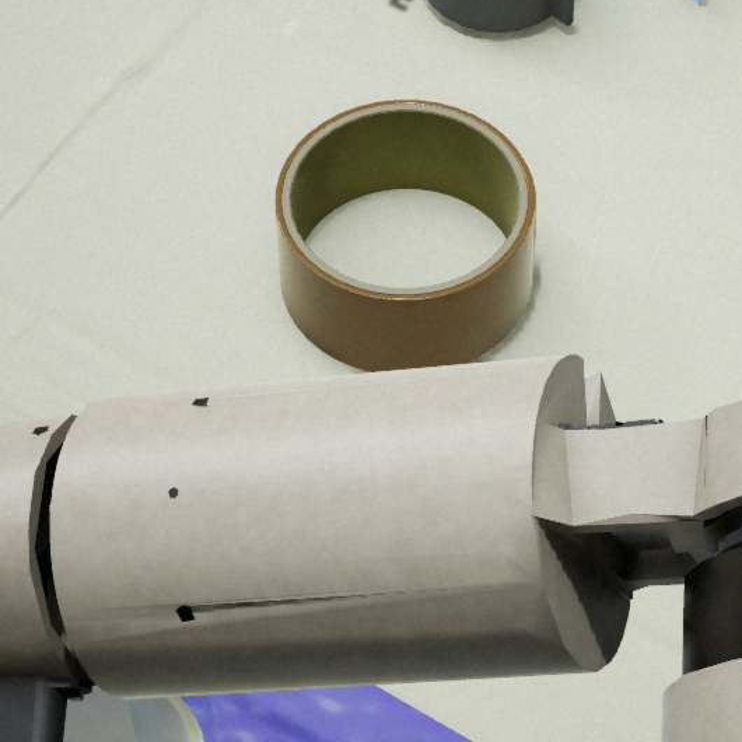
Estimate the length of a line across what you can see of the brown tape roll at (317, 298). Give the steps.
Real span ≈ 9.8 cm
Edges: (277, 242), (535, 226)
Apparent span = √((535 − 277)² + (242 − 226)²) = 258 px
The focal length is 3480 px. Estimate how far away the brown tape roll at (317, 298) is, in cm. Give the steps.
Distance = focal length × real span ÷ apparent span = 3480 × 9.8 ÷ 258 = 132.2 cm
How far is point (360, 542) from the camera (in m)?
0.738
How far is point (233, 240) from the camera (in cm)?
137.3
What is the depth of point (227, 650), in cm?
75.8
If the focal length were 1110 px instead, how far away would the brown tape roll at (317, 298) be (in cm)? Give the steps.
Distance = focal length × real span ÷ apparent span = 1110 × 9.8 ÷ 258 = 42.2 cm
